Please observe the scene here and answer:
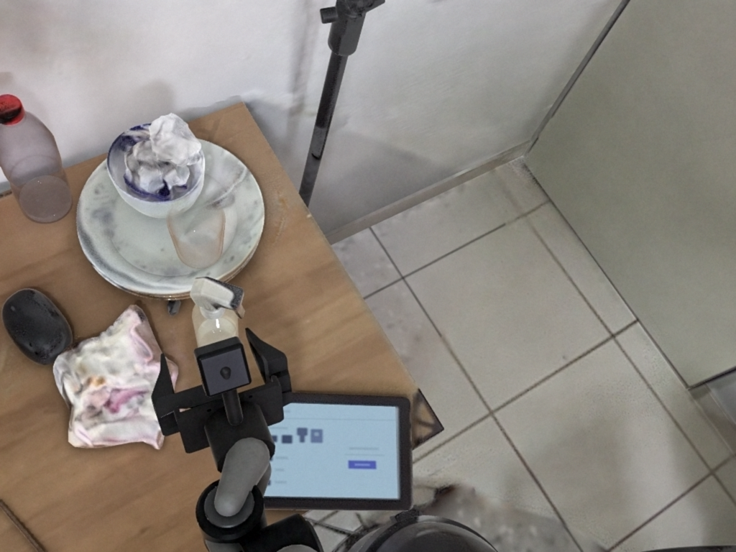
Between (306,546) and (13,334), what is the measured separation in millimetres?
464

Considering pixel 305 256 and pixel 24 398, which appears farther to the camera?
pixel 305 256

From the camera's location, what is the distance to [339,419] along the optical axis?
87.3 centimetres

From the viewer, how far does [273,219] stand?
97.5cm

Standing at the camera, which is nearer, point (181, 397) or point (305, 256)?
point (181, 397)

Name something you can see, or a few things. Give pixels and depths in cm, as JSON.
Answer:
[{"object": "translucent bottle", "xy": [36, 170], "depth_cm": 81.0}, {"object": "clear drinking glass", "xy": [203, 226], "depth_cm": 92.8}, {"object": "black mouse", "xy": [42, 318], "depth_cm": 83.7}, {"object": "white patterned cloth", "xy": [111, 394], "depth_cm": 82.0}, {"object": "crumpled tissues", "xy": [153, 159], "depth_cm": 87.6}]

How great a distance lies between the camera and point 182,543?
805mm

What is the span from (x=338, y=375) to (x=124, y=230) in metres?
0.33

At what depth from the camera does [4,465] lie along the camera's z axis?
806mm

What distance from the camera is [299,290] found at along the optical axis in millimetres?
942

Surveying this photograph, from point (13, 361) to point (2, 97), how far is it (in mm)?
303

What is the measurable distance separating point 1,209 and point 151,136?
225 millimetres

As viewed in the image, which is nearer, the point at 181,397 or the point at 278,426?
the point at 181,397

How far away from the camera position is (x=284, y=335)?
916mm

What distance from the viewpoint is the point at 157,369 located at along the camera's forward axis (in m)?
0.84

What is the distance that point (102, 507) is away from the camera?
0.81 m

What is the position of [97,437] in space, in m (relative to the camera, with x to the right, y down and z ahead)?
(-0.301, 0.179, 0.807)

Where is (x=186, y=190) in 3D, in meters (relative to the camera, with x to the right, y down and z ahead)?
(-0.236, -0.111, 0.945)
